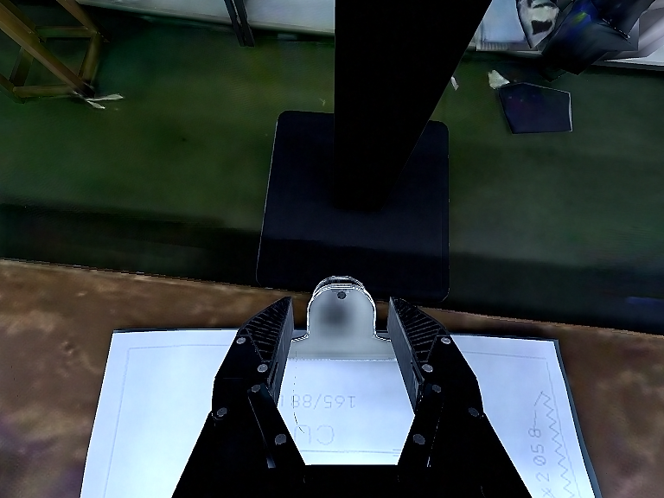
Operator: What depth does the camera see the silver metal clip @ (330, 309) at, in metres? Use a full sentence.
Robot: The depth of the silver metal clip @ (330, 309) is 0.194 m.
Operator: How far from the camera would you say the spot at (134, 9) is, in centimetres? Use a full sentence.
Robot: The z-distance from the camera to the spot at (134, 9) is 117.7 cm.
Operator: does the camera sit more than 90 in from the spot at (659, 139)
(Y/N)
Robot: N
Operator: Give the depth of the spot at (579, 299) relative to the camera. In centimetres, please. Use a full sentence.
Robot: The spot at (579, 299) lies at roughly 101.6 cm from the camera.
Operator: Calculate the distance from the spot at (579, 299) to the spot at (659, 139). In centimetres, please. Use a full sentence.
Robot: As the crow flies, the spot at (579, 299) to the spot at (659, 139) is 81.0 cm.
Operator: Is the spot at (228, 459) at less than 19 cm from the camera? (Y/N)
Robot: Y
